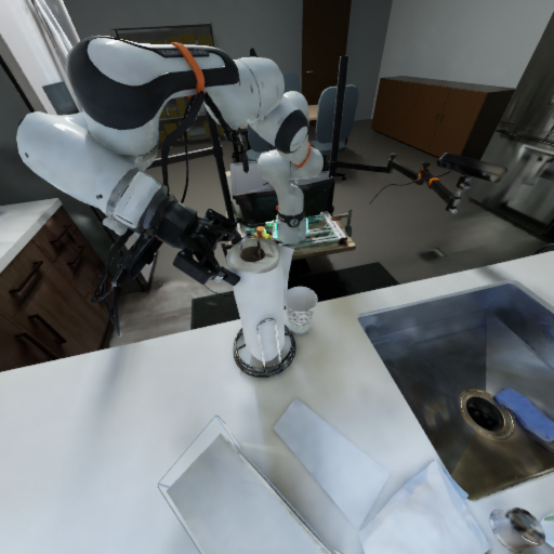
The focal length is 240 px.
Prompt: Find the depth of the blue sponge at (519,405). In m, please. Format: JSON
Response: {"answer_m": 0.656}

Prompt: Which object, point (416,492) or the black wire paper towel holder at (254,376), has more distance to the camera? Format: JSON
Response: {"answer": "black wire paper towel holder at (254,376)"}

Prompt: Less than 1.4 meters between the lens and point (523,324)? Format: JSON
Response: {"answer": true}

Prompt: What depth would a depth sensor at the camera report for the patterned paper cup at (306,303), in m? Format: JSON
Response: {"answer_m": 0.676}

Prompt: In this image, which is closer: point (463,442) or point (316,211)? Format: JSON
Response: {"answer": "point (463,442)"}

Prompt: Find the distance between point (422,388) and the camera. In m, please. Format: JSON
Response: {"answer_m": 0.717}

Prompt: What is the distance between point (523,324) and the patterned paper cup at (306,303), measured point to point, in m? Format: JSON
Response: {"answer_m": 0.733}

Prompt: Report the depth value at point (220,120). In m, please. Format: JSON
Response: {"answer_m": 0.432}

